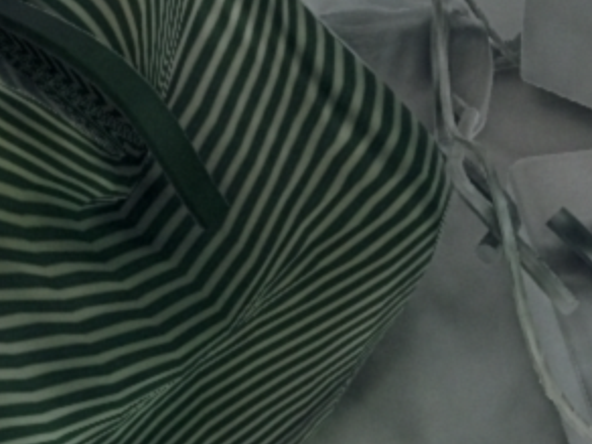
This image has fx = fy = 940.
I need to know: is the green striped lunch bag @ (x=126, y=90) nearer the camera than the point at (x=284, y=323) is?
Yes
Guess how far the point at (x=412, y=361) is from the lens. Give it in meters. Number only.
0.351
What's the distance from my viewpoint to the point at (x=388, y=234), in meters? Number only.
0.278
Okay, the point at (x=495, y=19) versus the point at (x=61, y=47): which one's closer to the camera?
point at (x=61, y=47)
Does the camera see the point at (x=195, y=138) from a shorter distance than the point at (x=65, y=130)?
No
